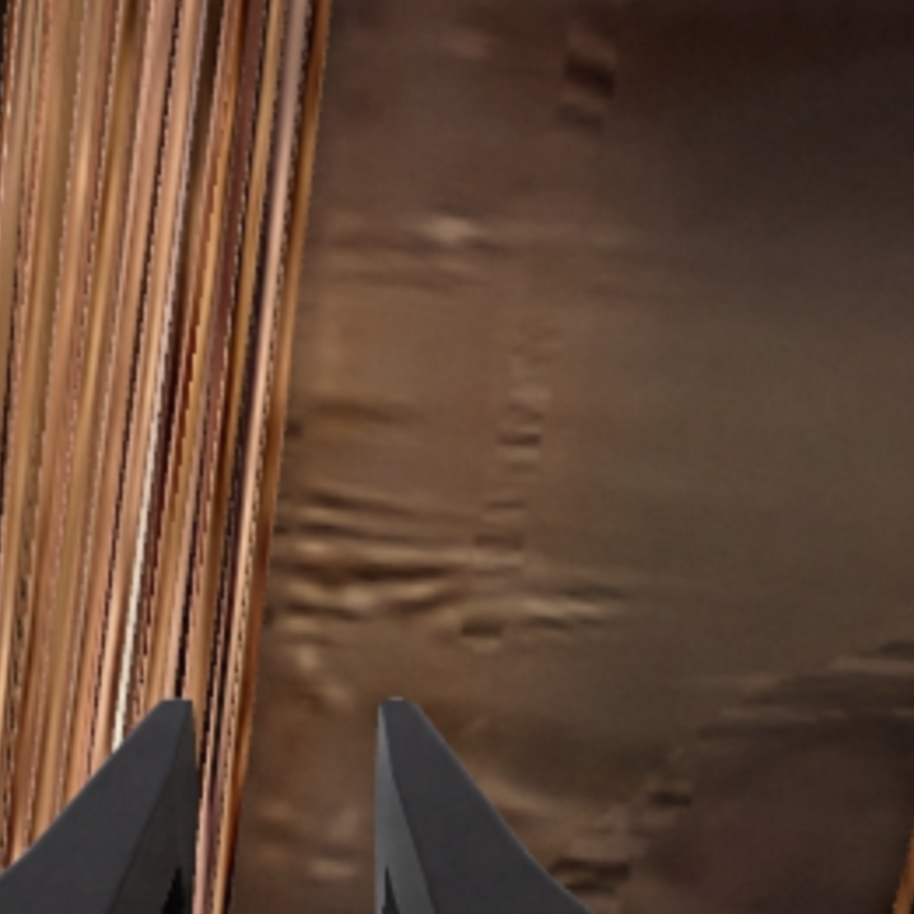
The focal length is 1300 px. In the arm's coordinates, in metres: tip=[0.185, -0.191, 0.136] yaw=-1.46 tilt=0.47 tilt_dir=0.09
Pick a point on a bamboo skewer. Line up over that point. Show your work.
Bamboo skewer: at (113, 141)
Where the gripper would land: (289, 623)
Gap right in the image ≈ -0.023 m
Gap up in the image ≈ 0.066 m
Image right, in the arm's axes = (cos(yaw), sin(yaw)) = (cos(-1.46), sin(-1.46)) = (0.111, -0.994)
Image up, in the arm's axes = (-sin(yaw), cos(yaw)) = (0.994, 0.111)
Move = gap right * image right + gap up * image up = -0.023 * (0.111, -0.994) + 0.066 * (0.994, 0.111) = (0.063, 0.030) m
Target = tip + move = (0.185, -0.191) + (0.063, 0.030) = (0.248, -0.161) m
Length of the move = sqrt(0.063^2 + 0.030^2) = 0.070 m
Lined up to begin with (within 0.02 m)? 0.070 >= 0.02, so no
